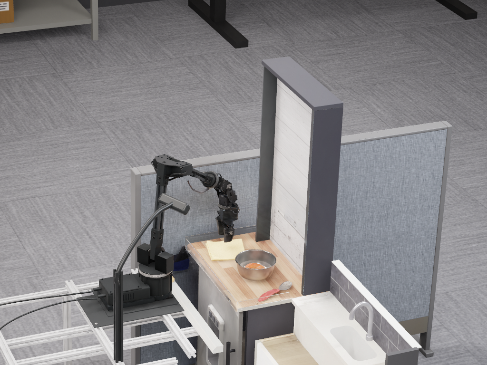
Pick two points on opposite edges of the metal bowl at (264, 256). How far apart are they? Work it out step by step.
Real span: about 10.6 cm
Edges: (236, 264), (274, 264)
Span in pixels = 274 - 236 = 38 px
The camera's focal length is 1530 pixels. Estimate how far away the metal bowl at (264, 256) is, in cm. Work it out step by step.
Depth = focal length * real span / span in pixels = 1530 * 10.6 / 38 = 426.8 cm
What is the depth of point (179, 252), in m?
4.529
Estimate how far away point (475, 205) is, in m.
6.096
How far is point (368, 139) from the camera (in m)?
4.633
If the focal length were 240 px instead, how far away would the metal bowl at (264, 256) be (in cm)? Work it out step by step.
Depth = focal length * real span / span in pixels = 240 * 10.6 / 38 = 66.9 cm
